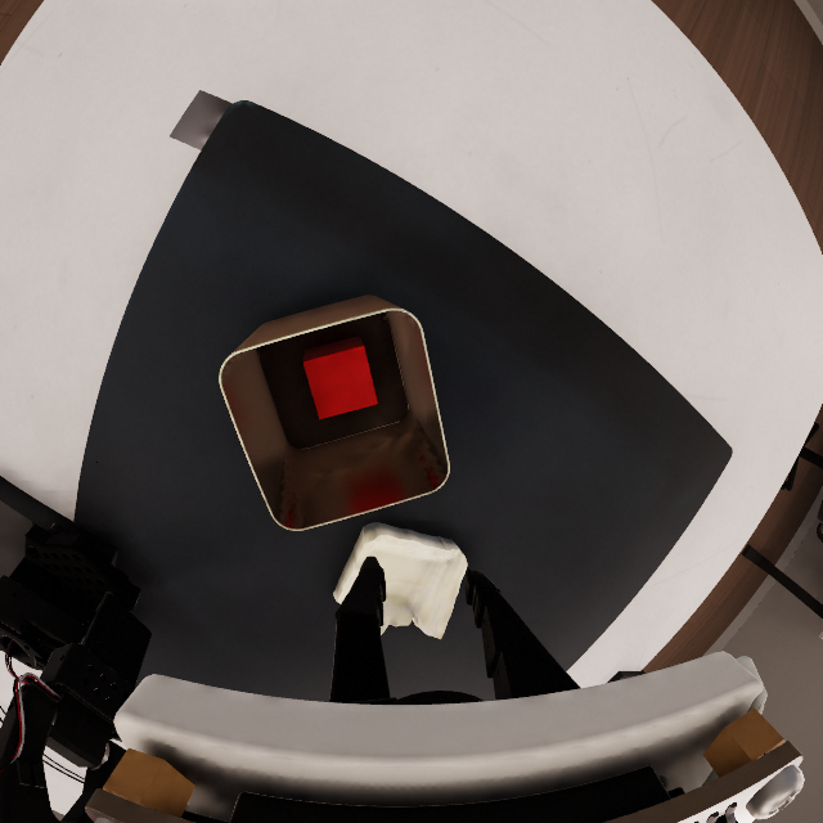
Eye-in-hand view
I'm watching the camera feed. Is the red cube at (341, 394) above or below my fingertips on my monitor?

Above.

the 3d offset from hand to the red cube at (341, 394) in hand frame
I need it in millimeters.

Left by 39 mm, then up by 38 mm, then forward by 77 mm.

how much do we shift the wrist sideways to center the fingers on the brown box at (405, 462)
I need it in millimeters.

Left by 9 mm.

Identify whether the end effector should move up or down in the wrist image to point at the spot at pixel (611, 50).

Up.

